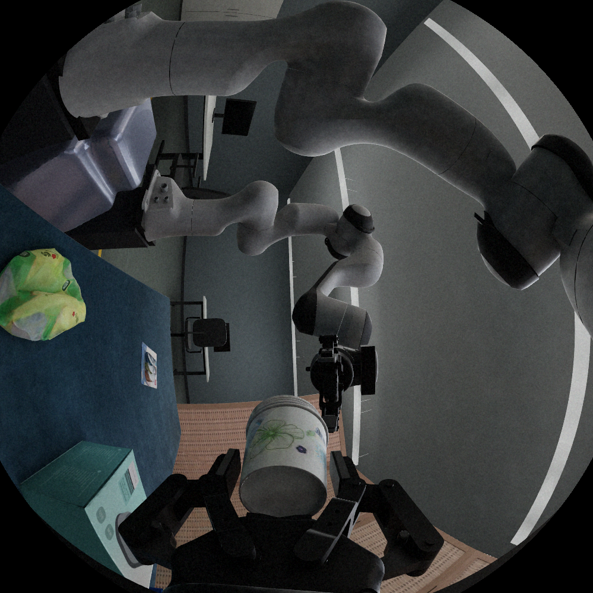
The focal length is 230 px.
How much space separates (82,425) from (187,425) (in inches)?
40.45

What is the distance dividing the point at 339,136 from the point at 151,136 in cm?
48.8

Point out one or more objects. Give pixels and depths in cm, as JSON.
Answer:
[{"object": "stacked white paper cups", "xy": [286, 469], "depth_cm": 10.4}, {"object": "paper cup", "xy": [259, 419], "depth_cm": 16.7}]

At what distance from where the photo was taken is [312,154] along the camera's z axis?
28.6 centimetres

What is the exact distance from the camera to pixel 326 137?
9.87 inches

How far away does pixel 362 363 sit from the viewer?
388 mm

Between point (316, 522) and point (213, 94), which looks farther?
point (213, 94)

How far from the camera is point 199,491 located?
8.8 centimetres

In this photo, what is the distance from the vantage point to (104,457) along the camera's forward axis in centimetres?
17.0

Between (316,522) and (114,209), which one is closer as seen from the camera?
(316,522)

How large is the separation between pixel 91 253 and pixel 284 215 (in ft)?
1.83

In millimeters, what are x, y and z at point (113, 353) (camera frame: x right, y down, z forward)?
(-381, 117, 368)

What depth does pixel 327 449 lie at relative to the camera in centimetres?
121.8

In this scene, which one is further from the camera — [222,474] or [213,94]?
[213,94]

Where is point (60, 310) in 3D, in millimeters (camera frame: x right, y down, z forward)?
(-253, 14, 156)

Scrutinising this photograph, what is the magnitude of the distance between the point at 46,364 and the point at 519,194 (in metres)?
0.58

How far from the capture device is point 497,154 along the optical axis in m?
0.17

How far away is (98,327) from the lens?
314 millimetres
